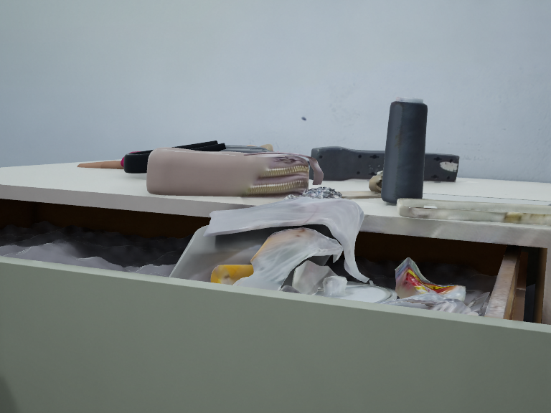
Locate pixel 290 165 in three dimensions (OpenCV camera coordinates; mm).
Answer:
(17, -45, 786)

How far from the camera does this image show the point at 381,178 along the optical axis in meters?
0.82

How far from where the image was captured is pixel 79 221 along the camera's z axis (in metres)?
1.03

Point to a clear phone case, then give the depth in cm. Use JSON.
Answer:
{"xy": [472, 208], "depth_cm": 71.8}

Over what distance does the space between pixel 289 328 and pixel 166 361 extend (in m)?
0.09

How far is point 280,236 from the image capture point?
0.59m

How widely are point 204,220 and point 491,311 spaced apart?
1.808 ft

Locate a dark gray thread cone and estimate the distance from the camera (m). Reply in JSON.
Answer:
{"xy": [399, 158], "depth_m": 0.742}

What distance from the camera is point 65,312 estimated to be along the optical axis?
469mm

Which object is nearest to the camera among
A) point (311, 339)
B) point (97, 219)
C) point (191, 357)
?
point (311, 339)

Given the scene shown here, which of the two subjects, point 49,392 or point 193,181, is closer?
point 49,392

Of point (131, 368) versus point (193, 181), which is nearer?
point (131, 368)

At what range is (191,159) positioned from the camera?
2.519ft

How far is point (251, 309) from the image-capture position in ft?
1.39

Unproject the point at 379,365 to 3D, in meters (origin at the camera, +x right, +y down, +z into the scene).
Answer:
(0.059, 0.089, 0.398)

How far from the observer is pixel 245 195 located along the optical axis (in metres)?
0.78

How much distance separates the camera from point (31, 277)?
1.562 ft

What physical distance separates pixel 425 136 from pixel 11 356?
46.3 cm

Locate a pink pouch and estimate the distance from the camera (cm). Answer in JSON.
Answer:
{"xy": [219, 175], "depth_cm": 77.2}

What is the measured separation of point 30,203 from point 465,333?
0.82m
